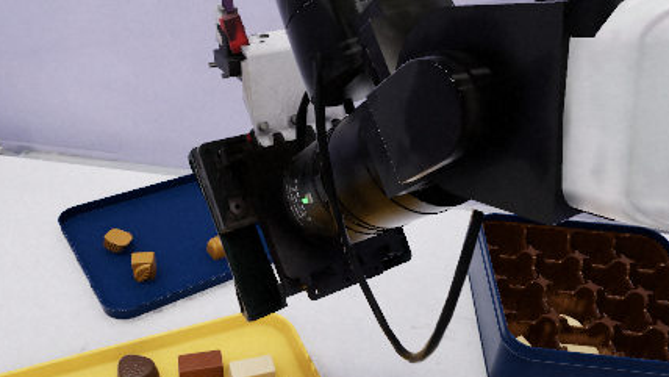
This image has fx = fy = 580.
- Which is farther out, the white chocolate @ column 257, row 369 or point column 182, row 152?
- Point column 182, row 152.
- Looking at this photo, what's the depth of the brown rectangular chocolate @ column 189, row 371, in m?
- Estimated at 0.453 m.
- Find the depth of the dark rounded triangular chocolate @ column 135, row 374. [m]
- 0.445 m.
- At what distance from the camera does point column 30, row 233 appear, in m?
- Maybe 0.613 m.
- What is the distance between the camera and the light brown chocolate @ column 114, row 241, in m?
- The camera is 0.585 m from the light brown chocolate @ column 114, row 241.
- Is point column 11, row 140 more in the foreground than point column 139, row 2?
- No
